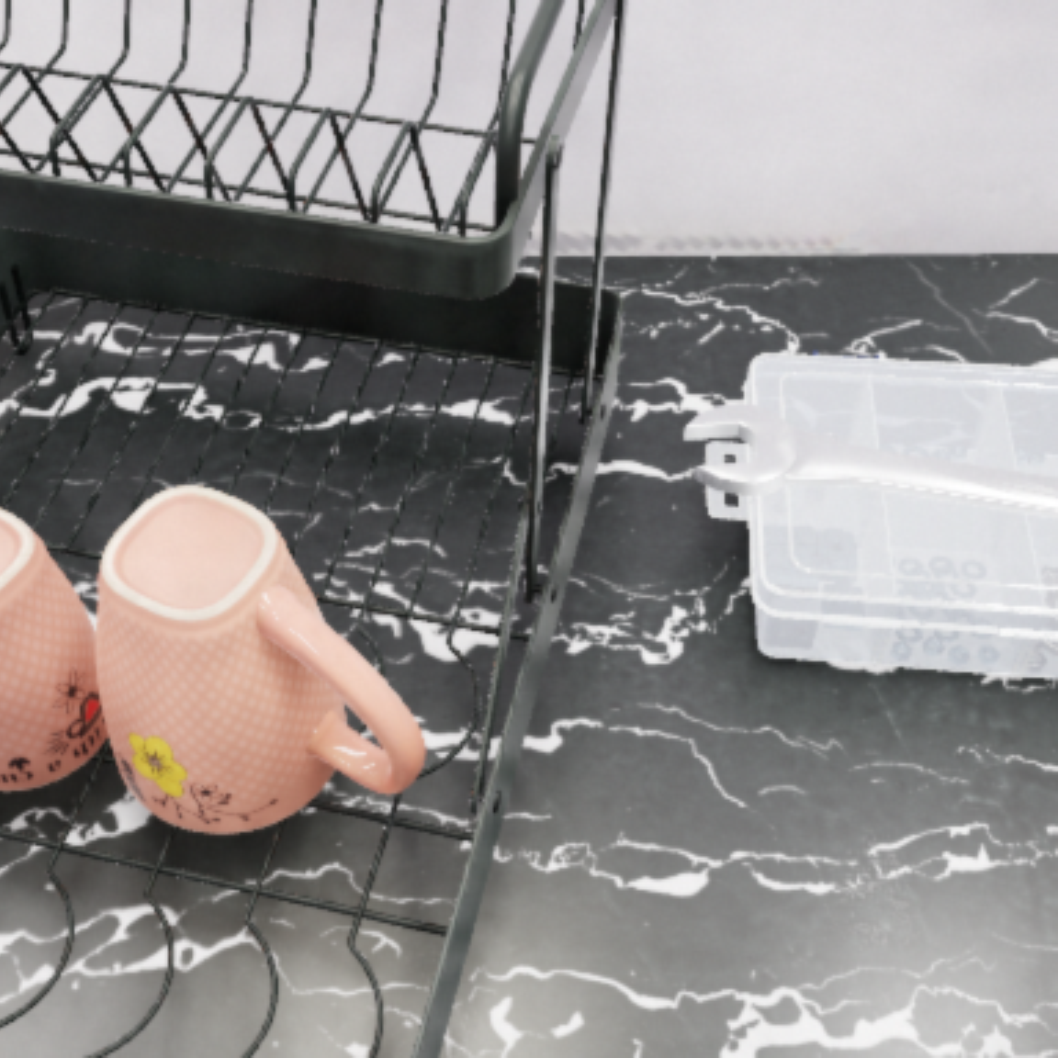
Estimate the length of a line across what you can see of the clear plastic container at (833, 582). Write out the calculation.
True size ≈ 6.6 cm
Edge pixels: (876, 666), (890, 493)
Size in the image = √((890 − 876)² + (666 − 493)²) = 174 px
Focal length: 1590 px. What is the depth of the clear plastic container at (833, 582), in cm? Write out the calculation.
Depth = focal length × true size / size in the image = 1590 × 6.6 / 174 = 60.3 cm
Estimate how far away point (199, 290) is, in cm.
71.8
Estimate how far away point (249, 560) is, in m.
0.482
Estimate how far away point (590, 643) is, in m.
0.617
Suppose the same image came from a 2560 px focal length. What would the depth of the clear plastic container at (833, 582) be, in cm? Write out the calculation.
Depth = focal length × true size / size in the image = 2560 × 6.6 / 174 = 97.1 cm
